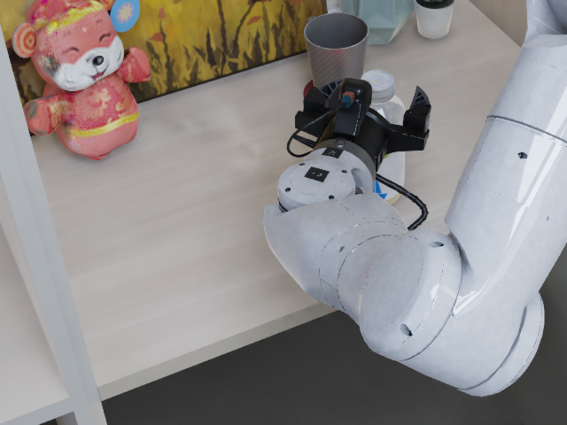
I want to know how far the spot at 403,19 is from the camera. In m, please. 1.65m
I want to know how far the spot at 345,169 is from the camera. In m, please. 1.12m
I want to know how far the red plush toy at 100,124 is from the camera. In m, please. 1.46m
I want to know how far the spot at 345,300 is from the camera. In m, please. 0.93m
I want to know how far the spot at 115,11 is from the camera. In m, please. 1.46m
